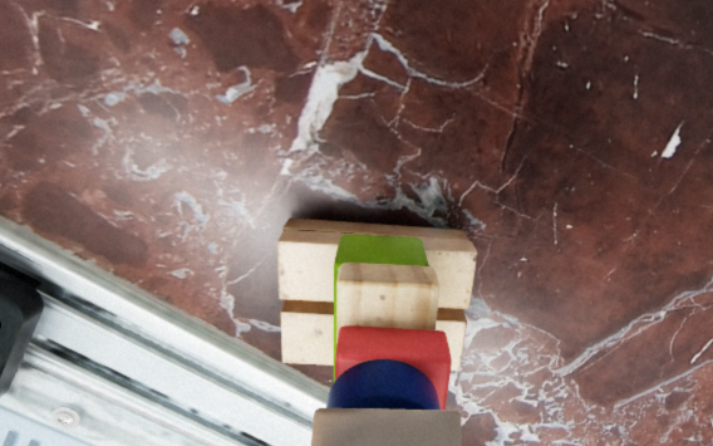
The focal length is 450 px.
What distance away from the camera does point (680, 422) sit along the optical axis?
214 mm

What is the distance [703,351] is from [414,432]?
201 millimetres

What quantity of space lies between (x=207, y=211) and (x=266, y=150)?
0.122 feet

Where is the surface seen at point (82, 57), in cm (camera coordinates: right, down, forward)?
(-9.8, -5.8, 18.4)

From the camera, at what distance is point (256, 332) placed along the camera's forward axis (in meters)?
0.21

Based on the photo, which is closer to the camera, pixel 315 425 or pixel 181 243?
pixel 315 425

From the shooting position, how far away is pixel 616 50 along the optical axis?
170 mm

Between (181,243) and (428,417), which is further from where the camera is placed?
(181,243)

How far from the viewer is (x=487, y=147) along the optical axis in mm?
183

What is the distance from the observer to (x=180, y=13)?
177 millimetres

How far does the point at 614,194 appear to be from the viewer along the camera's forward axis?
0.604ft

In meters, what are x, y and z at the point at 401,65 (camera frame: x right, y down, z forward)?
(0.018, -0.056, 0.177)

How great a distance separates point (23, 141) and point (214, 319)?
0.10 m

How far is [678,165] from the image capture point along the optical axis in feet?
0.59

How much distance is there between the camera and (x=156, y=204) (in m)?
0.20

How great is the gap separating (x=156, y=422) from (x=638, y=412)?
25.2cm

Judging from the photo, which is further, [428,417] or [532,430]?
[532,430]
